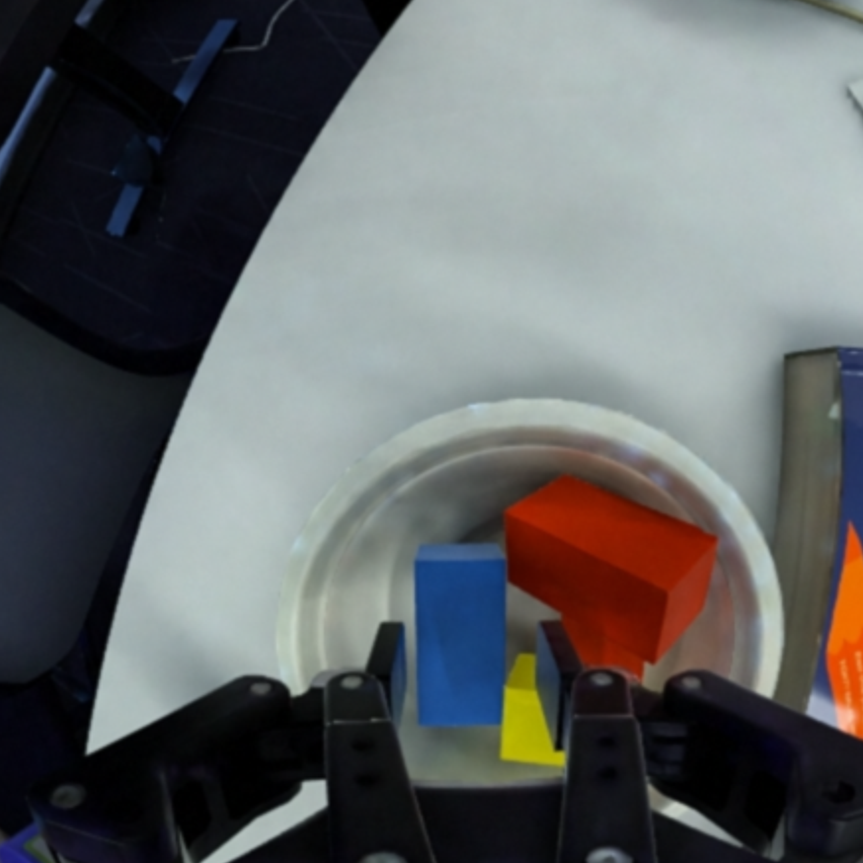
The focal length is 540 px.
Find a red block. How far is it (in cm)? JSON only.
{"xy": [575, 549], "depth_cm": 14.6}
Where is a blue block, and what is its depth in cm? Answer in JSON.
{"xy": [465, 619], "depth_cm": 16.7}
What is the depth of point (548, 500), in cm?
16.8
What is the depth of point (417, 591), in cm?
16.7
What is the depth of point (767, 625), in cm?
12.9
